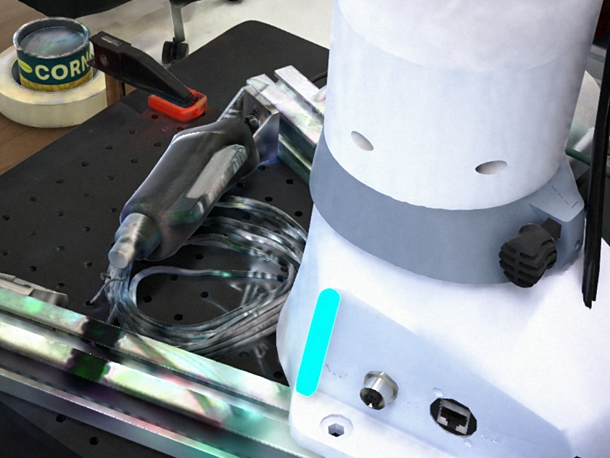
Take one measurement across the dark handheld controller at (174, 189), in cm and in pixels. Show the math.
Actual span ≈ 4.5 cm
Opposite edges: (153, 169), (205, 218)
Apparent span = √((205 - 153)² + (218 - 169)²) = 71 px
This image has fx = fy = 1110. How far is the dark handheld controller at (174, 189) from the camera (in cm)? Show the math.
Depth = focal length × actual span / apparent span = 1110 × 4.5 / 71 = 70.4 cm
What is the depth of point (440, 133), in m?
0.449
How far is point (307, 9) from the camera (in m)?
2.542
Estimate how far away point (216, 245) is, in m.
0.715
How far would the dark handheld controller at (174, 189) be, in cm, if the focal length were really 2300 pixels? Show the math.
Depth = focal length × actual span / apparent span = 2300 × 4.5 / 71 = 145.8 cm
